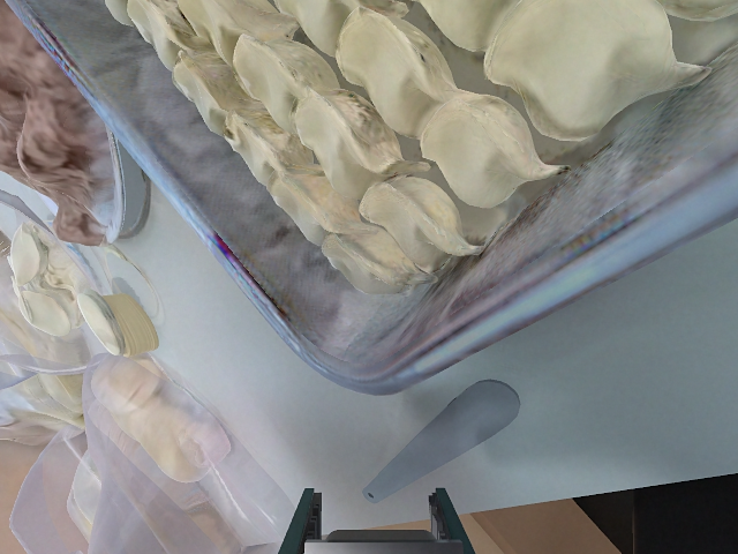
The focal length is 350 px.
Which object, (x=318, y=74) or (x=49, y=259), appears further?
(x=49, y=259)

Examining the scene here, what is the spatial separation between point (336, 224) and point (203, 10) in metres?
0.093

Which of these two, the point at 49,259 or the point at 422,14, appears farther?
the point at 49,259

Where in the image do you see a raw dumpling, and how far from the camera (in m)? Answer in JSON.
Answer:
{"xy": [367, 157], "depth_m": 0.108}

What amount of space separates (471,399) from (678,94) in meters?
0.133

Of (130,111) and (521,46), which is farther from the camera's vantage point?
(130,111)

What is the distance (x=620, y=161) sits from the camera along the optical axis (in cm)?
7.8

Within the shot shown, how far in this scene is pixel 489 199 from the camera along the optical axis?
100mm

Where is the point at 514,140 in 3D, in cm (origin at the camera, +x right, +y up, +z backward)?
(3.4, 3.2, -8.2)

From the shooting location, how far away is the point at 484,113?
84 mm

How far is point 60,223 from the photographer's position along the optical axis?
286 mm

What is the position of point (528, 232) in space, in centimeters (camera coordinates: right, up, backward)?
(4.2, 1.2, -9.2)

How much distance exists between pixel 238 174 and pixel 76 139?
140mm

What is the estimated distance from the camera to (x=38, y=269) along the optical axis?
0.375 metres

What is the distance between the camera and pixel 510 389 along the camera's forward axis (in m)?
0.151

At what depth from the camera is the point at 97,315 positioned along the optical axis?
1.132ft

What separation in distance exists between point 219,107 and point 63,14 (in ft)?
0.319

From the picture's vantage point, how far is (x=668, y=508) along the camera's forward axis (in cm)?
35.6

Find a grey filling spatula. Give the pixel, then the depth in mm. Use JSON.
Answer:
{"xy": [465, 421], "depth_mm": 172}
